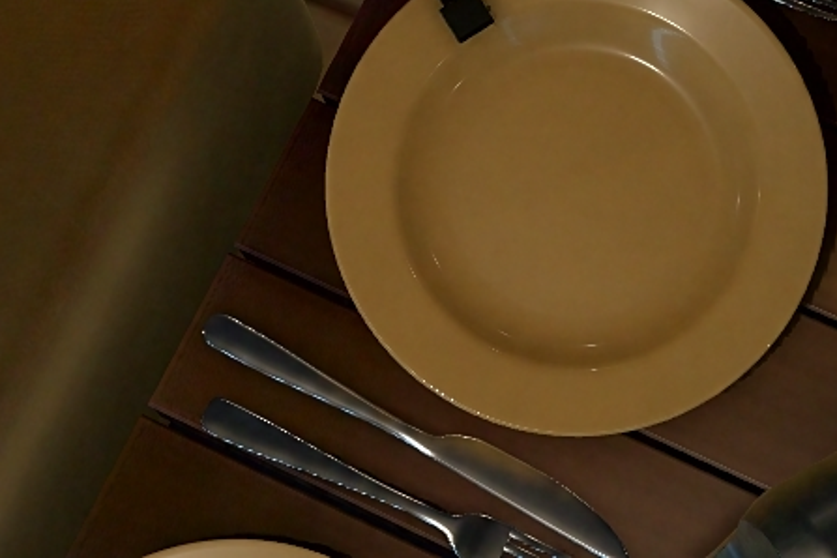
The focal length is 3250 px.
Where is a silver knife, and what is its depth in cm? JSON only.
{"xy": [270, 362], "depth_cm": 149.8}
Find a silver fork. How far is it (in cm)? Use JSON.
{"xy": [257, 437], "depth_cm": 148.6}
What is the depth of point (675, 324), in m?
1.465
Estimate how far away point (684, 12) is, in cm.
148.3
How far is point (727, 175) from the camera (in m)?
1.482
